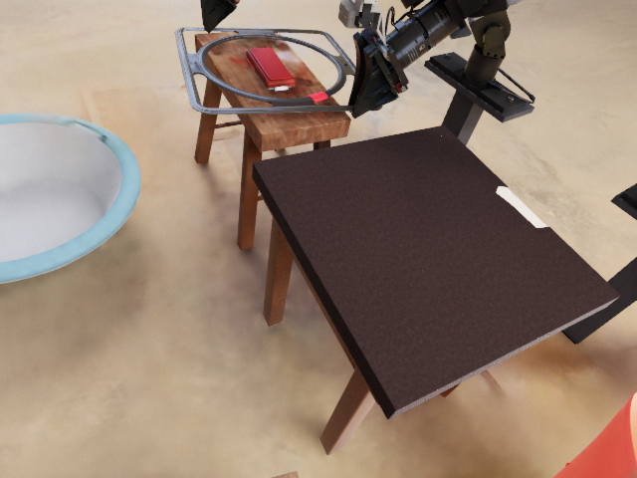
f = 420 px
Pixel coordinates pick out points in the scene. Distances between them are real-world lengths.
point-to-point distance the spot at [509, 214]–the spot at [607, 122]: 131 cm
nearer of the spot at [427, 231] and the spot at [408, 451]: The spot at [427, 231]
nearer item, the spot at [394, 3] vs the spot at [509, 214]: The spot at [509, 214]
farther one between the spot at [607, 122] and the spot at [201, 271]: The spot at [607, 122]
